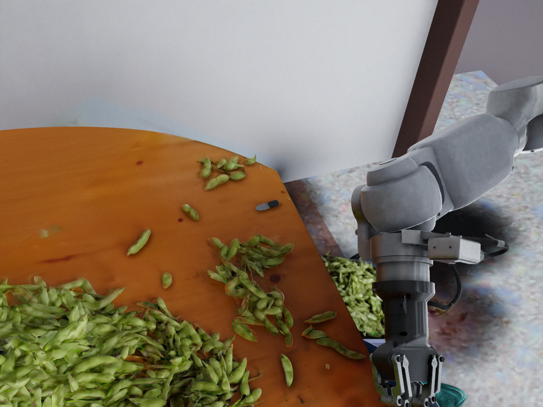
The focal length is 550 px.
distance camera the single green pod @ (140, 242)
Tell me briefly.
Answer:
The single green pod @ (140, 242) sits 840 millimeters from the camera.
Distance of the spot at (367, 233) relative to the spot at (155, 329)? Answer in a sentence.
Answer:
Measured point to point, the spot at (155, 329) and the spot at (367, 233) are 308 millimeters apart.
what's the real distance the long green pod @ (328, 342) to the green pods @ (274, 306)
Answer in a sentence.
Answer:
The segment joining the long green pod @ (328, 342) and the green pods @ (274, 306) has a length of 91 millimeters.
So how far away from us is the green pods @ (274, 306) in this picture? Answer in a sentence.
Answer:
From the look of it, the green pods @ (274, 306) are 778 millimeters from the camera.
